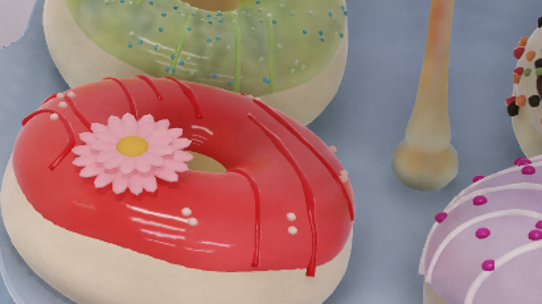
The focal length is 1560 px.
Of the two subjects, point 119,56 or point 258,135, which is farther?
point 119,56

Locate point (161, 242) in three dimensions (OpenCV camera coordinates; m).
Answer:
(-0.019, 0.015, 0.267)

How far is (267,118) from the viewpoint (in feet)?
1.006

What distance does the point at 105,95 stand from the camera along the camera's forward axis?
29.9cm

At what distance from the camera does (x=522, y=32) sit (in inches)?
15.27

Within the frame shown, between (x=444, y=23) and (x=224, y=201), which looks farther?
(x=444, y=23)

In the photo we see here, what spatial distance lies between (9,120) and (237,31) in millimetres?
52

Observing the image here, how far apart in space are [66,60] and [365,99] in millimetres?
71

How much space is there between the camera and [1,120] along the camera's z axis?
1.082 feet

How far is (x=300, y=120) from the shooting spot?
0.344 meters

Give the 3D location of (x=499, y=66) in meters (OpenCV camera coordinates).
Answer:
(0.055, -0.020, 0.377)

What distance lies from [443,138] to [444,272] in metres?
0.061

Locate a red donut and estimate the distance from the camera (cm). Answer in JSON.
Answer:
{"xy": [78, 205], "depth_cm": 27.1}

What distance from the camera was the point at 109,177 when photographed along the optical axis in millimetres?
269

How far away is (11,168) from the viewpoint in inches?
11.37

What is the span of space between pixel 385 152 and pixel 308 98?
0.021 m

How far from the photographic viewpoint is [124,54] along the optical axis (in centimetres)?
32.8
